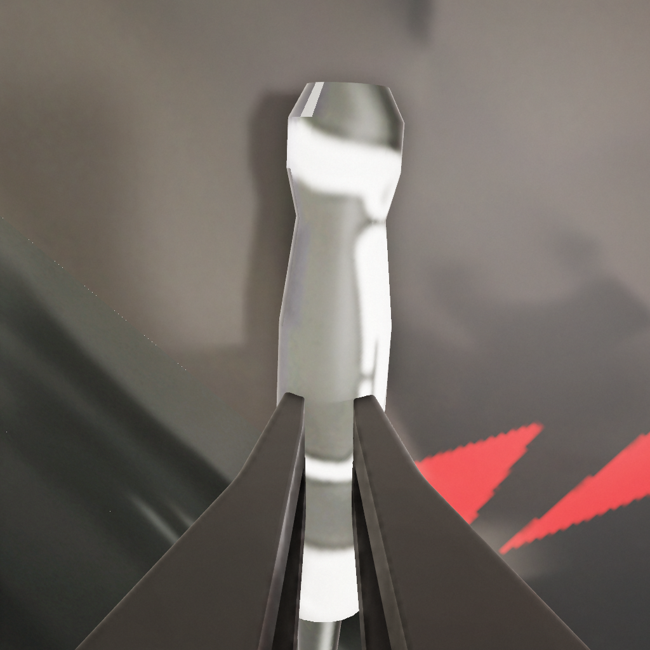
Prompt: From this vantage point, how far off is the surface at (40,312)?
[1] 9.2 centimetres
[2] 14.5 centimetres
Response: [2]

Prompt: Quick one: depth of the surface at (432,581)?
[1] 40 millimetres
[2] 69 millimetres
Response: [2]

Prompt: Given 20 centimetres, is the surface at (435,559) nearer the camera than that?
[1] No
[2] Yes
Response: [2]

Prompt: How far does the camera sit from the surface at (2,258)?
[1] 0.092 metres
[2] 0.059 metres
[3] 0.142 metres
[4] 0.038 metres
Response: [3]

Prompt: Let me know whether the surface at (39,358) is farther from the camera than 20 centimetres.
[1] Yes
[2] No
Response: [2]

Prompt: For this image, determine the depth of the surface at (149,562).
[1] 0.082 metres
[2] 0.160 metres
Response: [2]

